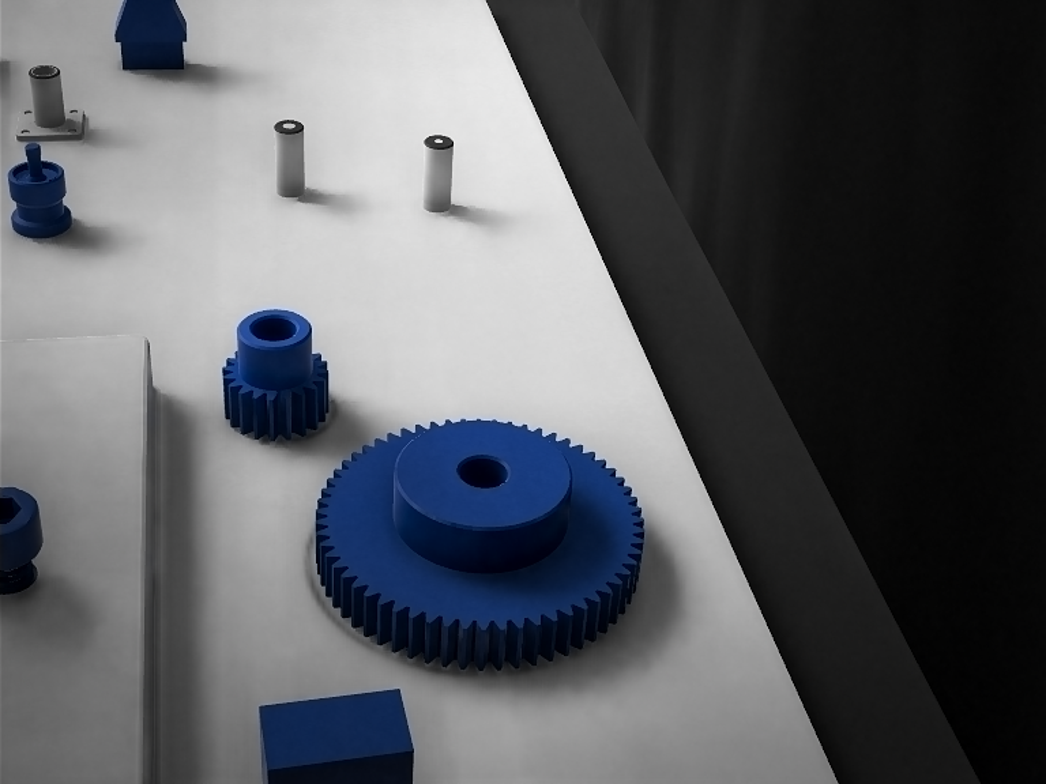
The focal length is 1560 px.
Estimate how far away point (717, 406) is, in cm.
35.8
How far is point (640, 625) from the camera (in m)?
0.286
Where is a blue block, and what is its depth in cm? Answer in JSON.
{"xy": [164, 22], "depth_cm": 46.4}
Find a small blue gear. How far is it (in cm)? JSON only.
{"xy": [293, 399], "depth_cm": 32.3}
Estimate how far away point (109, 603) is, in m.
0.262
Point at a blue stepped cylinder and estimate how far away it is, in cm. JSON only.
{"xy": [34, 181], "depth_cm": 38.2}
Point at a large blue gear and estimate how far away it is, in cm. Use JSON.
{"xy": [544, 553], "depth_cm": 28.4}
